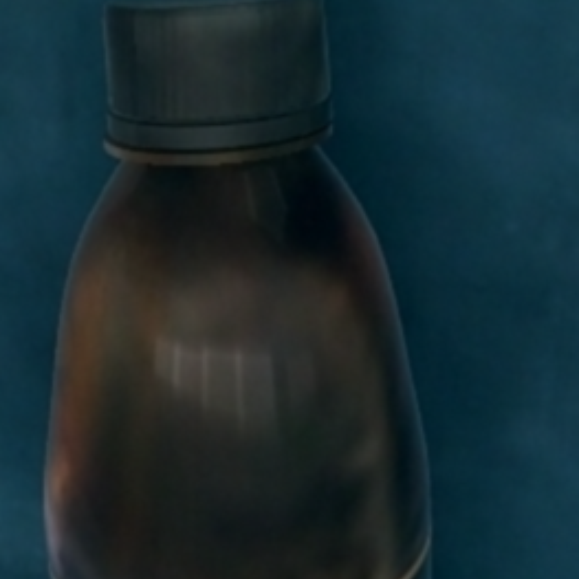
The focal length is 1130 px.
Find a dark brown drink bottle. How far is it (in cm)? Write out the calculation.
Location: (170, 481)
Opposite edges: (48, 434), (422, 426)
Apparent size = √((422 - 48)² + (434 - 426)²) = 374 px
True size ≈ 5.2 cm
Distance from the camera = focal length × true size / apparent size = 1130 × 5.2 / 374 = 15.7 cm
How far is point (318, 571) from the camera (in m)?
0.147
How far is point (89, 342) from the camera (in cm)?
15.0
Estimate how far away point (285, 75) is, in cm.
14.5
